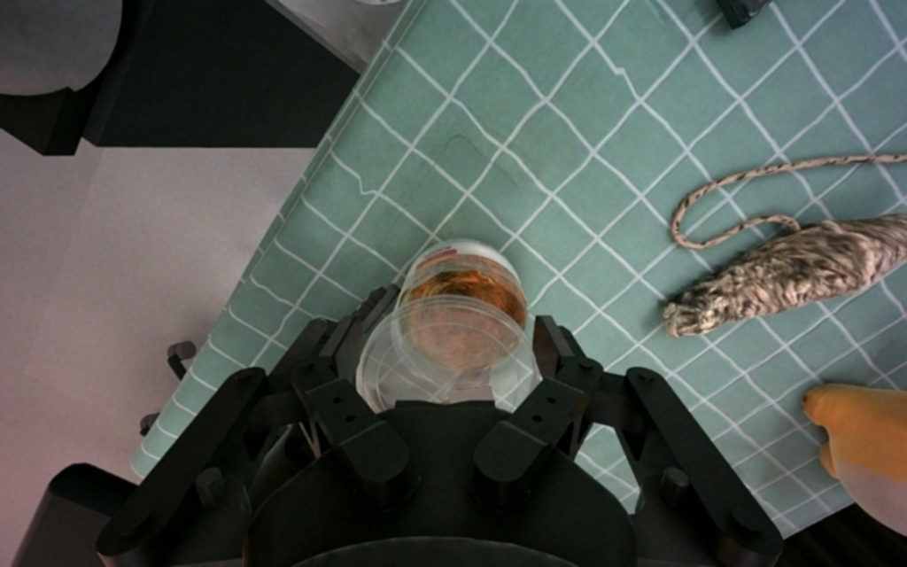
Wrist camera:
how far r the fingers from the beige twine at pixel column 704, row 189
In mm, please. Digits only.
199

